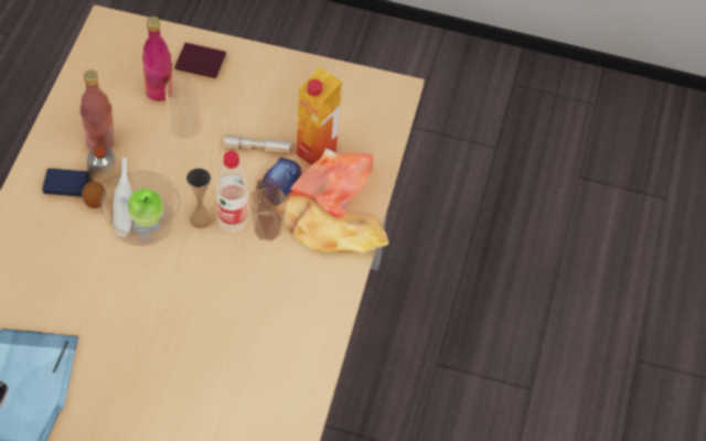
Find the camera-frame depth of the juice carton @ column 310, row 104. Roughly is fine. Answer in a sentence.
In this image, the depth of the juice carton @ column 310, row 104 is roughly 281 cm.
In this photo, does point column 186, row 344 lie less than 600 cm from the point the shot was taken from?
yes
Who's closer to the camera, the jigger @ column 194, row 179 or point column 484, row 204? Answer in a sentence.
Looking at the jigger @ column 194, row 179 and point column 484, row 204, what sits nearer the lens is the jigger @ column 194, row 179.
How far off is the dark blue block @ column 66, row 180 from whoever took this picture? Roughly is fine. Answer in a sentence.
Judging by eye, the dark blue block @ column 66, row 180 is 288 cm from the camera.
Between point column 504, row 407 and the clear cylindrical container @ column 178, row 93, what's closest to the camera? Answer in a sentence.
Of the two, point column 504, row 407 and the clear cylindrical container @ column 178, row 93, the one nearest the camera is the clear cylindrical container @ column 178, row 93.
